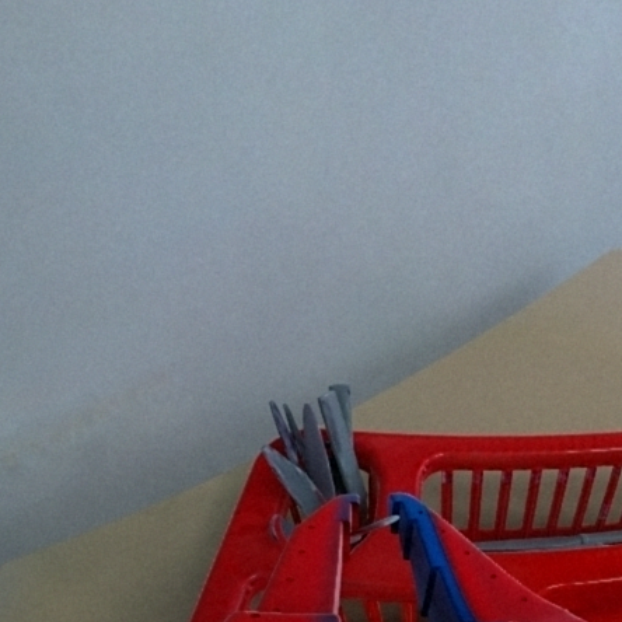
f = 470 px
For the arm to point straight at the long grey utensil at (481, 545), its up/down shift in the gripper's own frame is 9.8 centimetres down.
With the gripper as reference, the long grey utensil at (481, 545) sits to the right.
The sideways correction needed to align the end effector with the grey knife at (315, 457) is 0.6 centimetres left.
The forward offset of the grey knife at (315, 457) from the gripper's fingertips along the tool axis is 8.8 centimetres.
The approach-axis offset between the TCP and the long grey utensil at (481, 545) is 8.3 centimetres.
